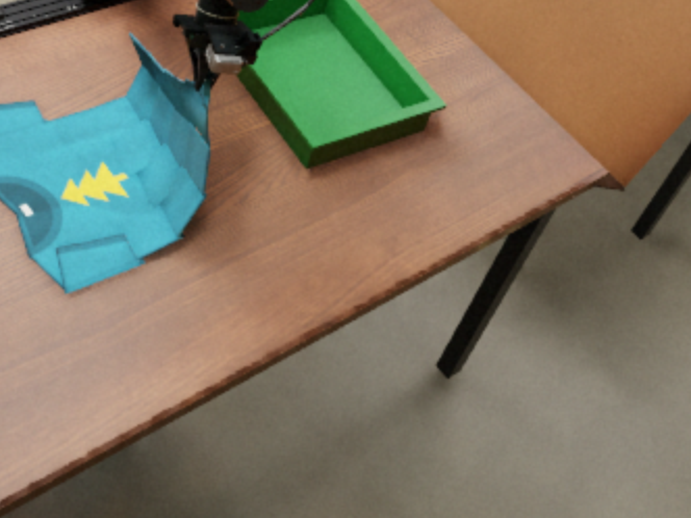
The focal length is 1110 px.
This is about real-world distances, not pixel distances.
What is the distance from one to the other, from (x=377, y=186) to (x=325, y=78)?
258mm

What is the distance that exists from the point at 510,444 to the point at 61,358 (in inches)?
50.09

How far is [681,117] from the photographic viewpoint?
74.27 inches

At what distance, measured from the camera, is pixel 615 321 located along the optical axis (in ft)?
9.250

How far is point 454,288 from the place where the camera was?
2.758 m

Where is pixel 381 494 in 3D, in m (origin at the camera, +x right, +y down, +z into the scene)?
(0.078, 0.487, 2.371)

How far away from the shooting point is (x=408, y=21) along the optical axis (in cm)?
216.8

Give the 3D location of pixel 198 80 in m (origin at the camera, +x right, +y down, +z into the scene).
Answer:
(-0.206, -0.253, 1.557)

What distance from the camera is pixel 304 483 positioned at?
92.26 inches

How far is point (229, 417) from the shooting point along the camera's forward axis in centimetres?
239.4

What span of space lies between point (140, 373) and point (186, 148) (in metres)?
0.350

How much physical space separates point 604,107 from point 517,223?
0.972 feet

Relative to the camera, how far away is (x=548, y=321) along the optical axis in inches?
108.89

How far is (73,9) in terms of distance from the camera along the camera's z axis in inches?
76.05

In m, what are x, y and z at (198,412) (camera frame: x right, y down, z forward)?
(-0.305, 0.319, 2.383)

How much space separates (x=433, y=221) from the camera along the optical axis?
6.092 feet

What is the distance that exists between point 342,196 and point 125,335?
449 millimetres

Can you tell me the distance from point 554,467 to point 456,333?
14.60 inches
